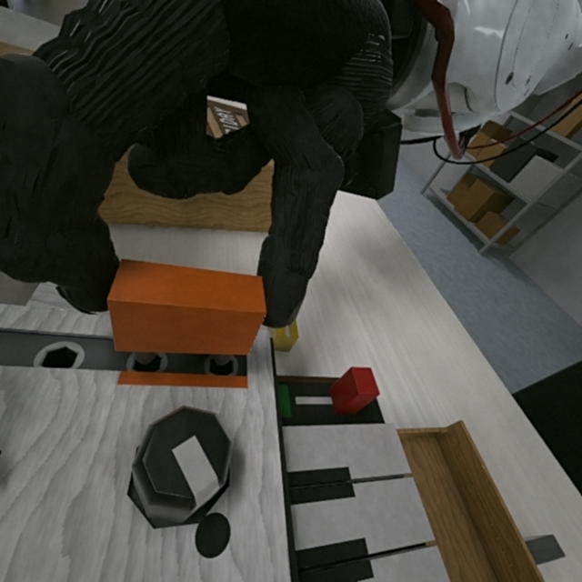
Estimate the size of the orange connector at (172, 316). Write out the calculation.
Real size ≈ 4.2 cm
Opposite edges: (108, 308), (259, 327)
Size in pixels = √((259 − 108)² + (327 − 308)²) = 152 px
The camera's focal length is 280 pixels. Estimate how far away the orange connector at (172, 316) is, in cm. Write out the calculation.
Depth = focal length × real size / size in pixels = 280 × 4.2 / 152 = 7.7 cm
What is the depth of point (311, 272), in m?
0.10
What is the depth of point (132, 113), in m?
0.06
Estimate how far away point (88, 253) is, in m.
0.07
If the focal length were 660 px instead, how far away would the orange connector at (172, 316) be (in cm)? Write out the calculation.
Depth = focal length × real size / size in pixels = 660 × 4.2 / 152 = 18.2 cm
